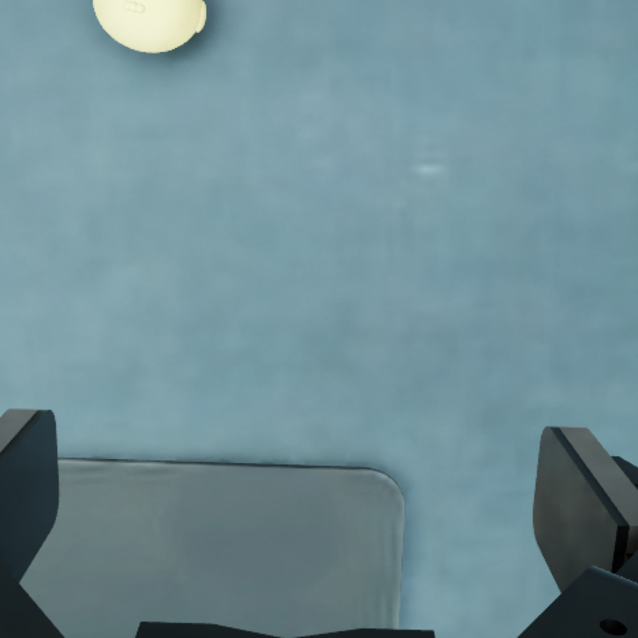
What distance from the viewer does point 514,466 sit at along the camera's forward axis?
32.7 cm

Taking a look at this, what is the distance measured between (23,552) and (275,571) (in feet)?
0.709

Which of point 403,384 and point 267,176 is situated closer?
point 267,176

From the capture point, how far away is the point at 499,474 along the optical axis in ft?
1.076

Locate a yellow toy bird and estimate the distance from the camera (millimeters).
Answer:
[134, 12], 249 millimeters

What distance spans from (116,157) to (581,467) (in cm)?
21.9

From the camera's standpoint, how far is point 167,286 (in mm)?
308

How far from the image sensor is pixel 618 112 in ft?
0.956

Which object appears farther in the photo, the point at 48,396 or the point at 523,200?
the point at 48,396

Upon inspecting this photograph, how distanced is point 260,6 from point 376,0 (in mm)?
40

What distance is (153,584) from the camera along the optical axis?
13.28 inches

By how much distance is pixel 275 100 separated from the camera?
0.952 feet

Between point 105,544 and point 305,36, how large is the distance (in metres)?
0.210

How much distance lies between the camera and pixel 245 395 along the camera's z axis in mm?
319

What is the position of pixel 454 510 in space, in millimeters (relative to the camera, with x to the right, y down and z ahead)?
(54, 76, 332)

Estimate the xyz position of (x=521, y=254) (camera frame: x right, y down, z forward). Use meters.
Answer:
(0.074, -0.024, 0.305)

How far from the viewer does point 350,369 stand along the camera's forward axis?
0.316 meters

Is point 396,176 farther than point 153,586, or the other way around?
point 153,586
